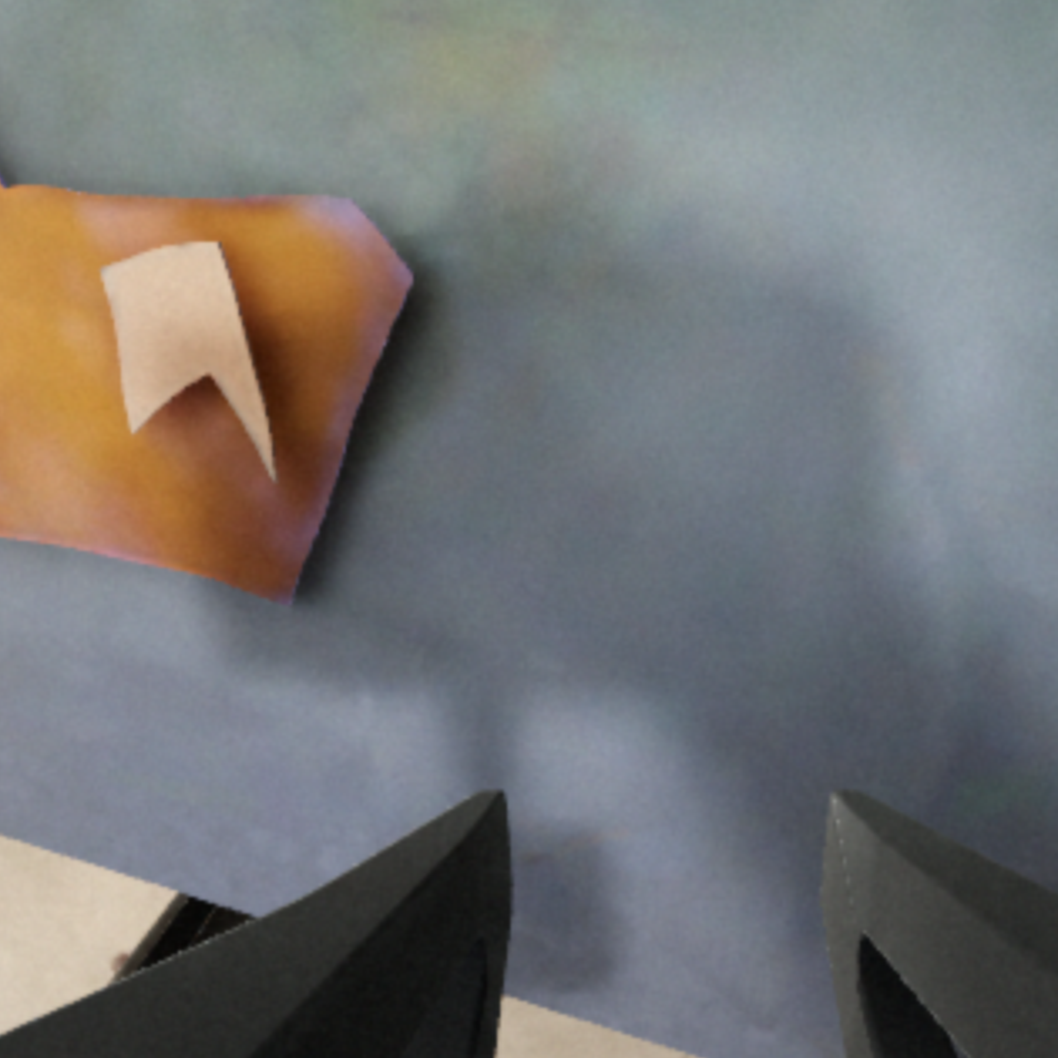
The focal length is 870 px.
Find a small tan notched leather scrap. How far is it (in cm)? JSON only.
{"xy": [193, 310], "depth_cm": 14.5}
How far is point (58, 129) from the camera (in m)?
0.141
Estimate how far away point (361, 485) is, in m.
0.162
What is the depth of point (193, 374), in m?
0.149
